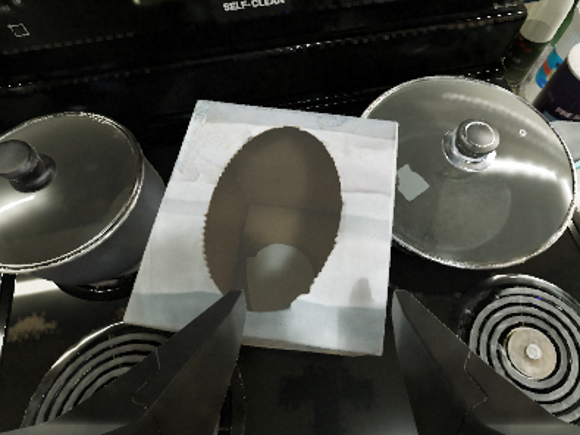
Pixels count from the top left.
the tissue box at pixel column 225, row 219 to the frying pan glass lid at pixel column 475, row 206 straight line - 28.2 centimetres
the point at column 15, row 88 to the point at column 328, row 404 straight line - 53.4 centimetres
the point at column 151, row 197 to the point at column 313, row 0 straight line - 28.7 centimetres
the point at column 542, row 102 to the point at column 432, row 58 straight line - 17.6 centimetres
